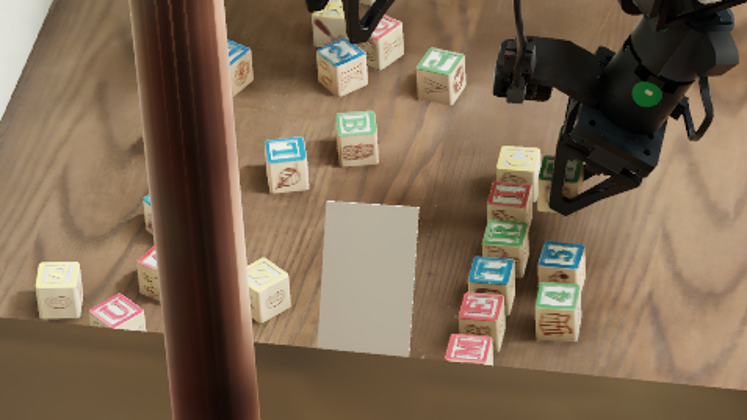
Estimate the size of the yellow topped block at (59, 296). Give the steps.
Physical size ~ 4.1 cm
Edge pixels: (59, 261), (59, 317)
Size in pixels = 317 - 261 = 56 px
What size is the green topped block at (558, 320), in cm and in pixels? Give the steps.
Physical size ~ 4.2 cm
Edge pixels: (558, 283), (558, 341)
Size in pixels = 341 - 283 = 58 px
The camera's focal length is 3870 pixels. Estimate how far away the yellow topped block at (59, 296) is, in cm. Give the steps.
Distance from the camera = focal length * physical size / size in pixels = 3870 * 4.1 / 56 = 283.3 cm
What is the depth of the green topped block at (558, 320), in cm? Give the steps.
Distance from the camera = focal length * physical size / size in pixels = 3870 * 4.2 / 58 = 280.2 cm
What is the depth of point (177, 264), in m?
1.79
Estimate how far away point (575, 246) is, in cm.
283.9
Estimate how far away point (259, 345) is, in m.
1.87
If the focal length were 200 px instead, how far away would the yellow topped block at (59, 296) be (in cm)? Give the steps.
Distance from the camera = focal length * physical size / size in pixels = 200 * 4.1 / 56 = 14.6 cm
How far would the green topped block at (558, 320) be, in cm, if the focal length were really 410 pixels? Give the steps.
Distance from the camera = focal length * physical size / size in pixels = 410 * 4.2 / 58 = 29.7 cm
